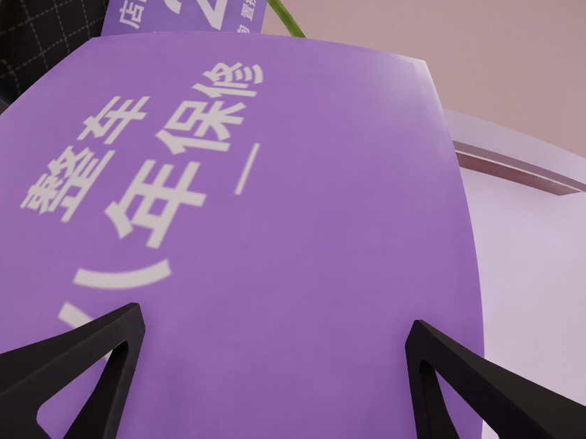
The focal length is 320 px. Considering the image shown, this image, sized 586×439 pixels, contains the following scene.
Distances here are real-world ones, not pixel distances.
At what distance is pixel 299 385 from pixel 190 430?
1.74 inches

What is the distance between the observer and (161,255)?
0.14m

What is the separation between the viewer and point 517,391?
2.10 inches

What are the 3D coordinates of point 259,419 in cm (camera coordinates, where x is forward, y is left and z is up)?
(9.9, 1.1, -7.2)

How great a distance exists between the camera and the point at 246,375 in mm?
109

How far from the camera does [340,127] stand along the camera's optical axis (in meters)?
0.20

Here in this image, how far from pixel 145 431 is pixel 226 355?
0.04 metres

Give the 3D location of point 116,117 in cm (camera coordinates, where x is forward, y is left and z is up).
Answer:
(19.6, 12.6, 7.4)

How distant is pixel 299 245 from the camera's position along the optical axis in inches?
5.67

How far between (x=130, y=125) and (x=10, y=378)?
18.6cm

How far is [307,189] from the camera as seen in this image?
0.16 metres

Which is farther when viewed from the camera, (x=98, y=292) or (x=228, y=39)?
(x=228, y=39)

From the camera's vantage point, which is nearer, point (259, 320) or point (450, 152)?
point (259, 320)

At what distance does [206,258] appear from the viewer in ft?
0.45

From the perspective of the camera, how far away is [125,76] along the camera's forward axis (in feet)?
0.77

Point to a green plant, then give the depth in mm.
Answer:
(294,25), 754 mm

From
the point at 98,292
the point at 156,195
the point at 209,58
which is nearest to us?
the point at 98,292

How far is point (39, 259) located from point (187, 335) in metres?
0.09
